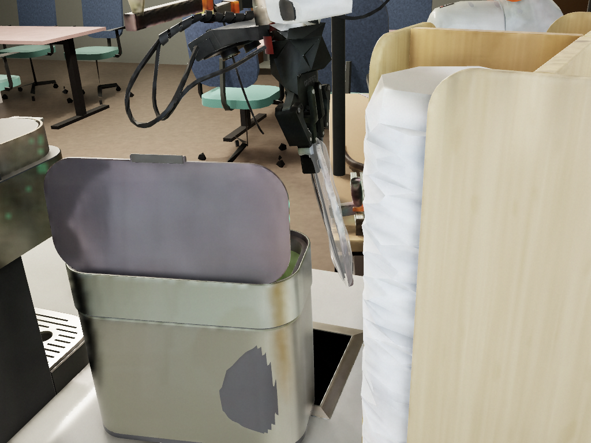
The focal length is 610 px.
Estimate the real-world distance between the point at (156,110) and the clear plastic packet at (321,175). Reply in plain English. Straight line: 21.3cm.
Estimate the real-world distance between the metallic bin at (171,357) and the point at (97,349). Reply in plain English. Straight line: 8.3cm.
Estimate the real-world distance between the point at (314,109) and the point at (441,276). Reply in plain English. Straight line: 43.7cm.
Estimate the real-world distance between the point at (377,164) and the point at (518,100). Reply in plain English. Straight line: 8.4cm.
